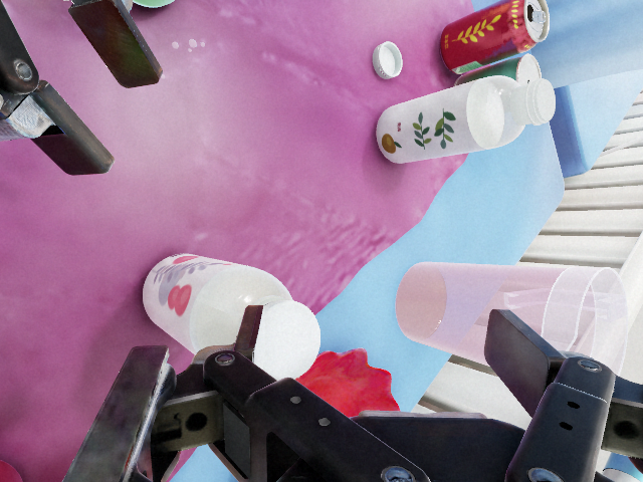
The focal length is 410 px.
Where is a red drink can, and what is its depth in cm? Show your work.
Location: (496, 36)
Edges: (485, 7), (503, 59)
Apparent size = √((503 − 485)² + (59 − 7)²) = 55 px
Actual size ≈ 6.4 cm
Depth = focal length × actual size ÷ apparent size = 410 × 6.4 ÷ 55 = 47.7 cm
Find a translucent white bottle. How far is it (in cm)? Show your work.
Location: (452, 112)
Edges: (457, 85), (474, 151)
Apparent size = √((474 − 457)² + (151 − 85)²) = 68 px
Actual size ≈ 6.6 cm
Depth = focal length × actual size ÷ apparent size = 410 × 6.6 ÷ 68 = 39.8 cm
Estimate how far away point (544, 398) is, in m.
0.092
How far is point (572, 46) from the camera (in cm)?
67.7
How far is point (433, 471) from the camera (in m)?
0.079
